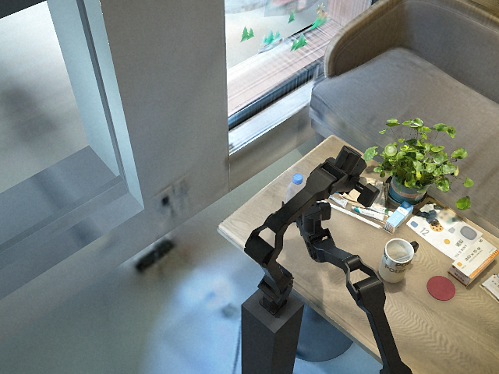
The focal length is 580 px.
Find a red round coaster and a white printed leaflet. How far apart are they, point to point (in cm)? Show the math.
Red round coaster: pixel (439, 292), depth ~ 185.0 cm
White printed leaflet: pixel (426, 221), depth ~ 203.3 cm
Offset across the image ~ 21.6 cm
Depth offset = 203.3 - 185.0 = 18.3 cm
Straight-line distance = sqrt(offset across the image**2 + depth offset**2) = sqrt(21.6**2 + 18.3**2) = 28.3 cm
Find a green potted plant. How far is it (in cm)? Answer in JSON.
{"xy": [404, 170], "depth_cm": 200.3}
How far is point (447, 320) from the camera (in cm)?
179.1
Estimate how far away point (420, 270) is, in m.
1.905
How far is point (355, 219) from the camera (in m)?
2.032
